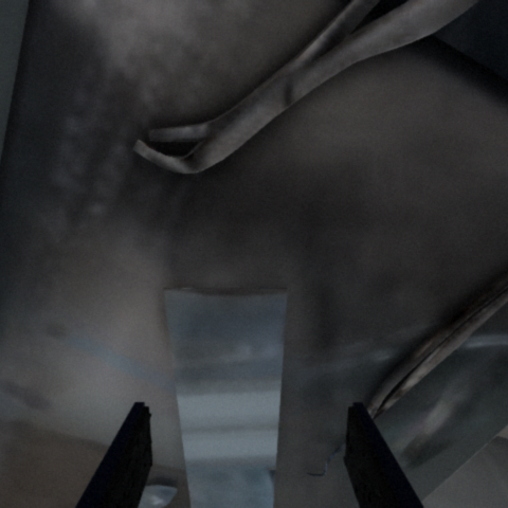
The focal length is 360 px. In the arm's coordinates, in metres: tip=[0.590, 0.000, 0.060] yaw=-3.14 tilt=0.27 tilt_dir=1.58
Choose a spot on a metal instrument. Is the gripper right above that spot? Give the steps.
Metal instrument: at (376, 400)
Spot straight below the gripper: (248, 375)
Error right in the image ≈ 0.060 m
Error up in the image ≈ -0.014 m
Image right, in the arm's axes = (cos(yaw), sin(yaw)) = (cos(-3.14), sin(-3.14)) = (-1.000, -0.002)
Image up, in the arm's axes = (-sin(yaw), cos(yaw)) = (0.002, -1.000)
Move = error right * image right + error up * image up = 0.060 * (-1.000, -0.002) + (-0.014) * (0.002, -1.000) = (-0.060, 0.014) m
New position = tip + move = (0.590, 0.000) + (-0.060, 0.014) = (0.530, 0.014) m
Distance to move = sqrt((-0.060)^2 + 0.014^2) = 0.062 m
Lined up (within 0.02 m)? 0.062 >= 0.02, so no
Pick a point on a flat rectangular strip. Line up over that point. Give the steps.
Flat rectangular strip: at (229, 366)
Spot straight below the gripper: (248, 375)
Error right in the image ≈ -0.009 m
Error up in the image ≈ 0.005 m
Image right, in the arm's axes = (cos(yaw), sin(yaw)) = (cos(-3.14), sin(-3.14)) = (-1.000, -0.002)
Image up, in the arm's axes = (-sin(yaw), cos(yaw)) = (0.002, -1.000)
Move = error right * image right + error up * image up = -0.009 * (-1.000, -0.002) + 0.005 * (0.002, -1.000) = (0.009, -0.005) m
New position = tip + move = (0.590, 0.000) + (0.009, -0.005) = (0.599, -0.005) m
Distance to move = sqrt(0.009^2 + (-0.005)^2) = 0.010 m
Already lined up (within 0.02 m)? 0.010 < 0.02, so yes
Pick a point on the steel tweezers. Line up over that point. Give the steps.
Steel tweezers: at (432, 360)
Spot straight below the gripper: (248, 375)
Error right in the image ≈ 0.080 m
Error up in the image ≈ 0.012 m
Image right, in the arm's axes = (cos(yaw), sin(yaw)) = (cos(-3.14), sin(-3.14)) = (-1.000, -0.002)
Image up, in the arm's axes = (-sin(yaw), cos(yaw)) = (0.002, -1.000)
Move = error right * image right + error up * image up = 0.080 * (-1.000, -0.002) + 0.012 * (0.002, -1.000) = (-0.080, -0.012) m
New position = tip + move = (0.590, 0.000) + (-0.080, -0.012) = (0.510, -0.012) m
Distance to move = sqrt((-0.080)^2 + (-0.012)^2) = 0.081 m
Already lined up (within 0.02 m)? 0.081 >= 0.02, so no
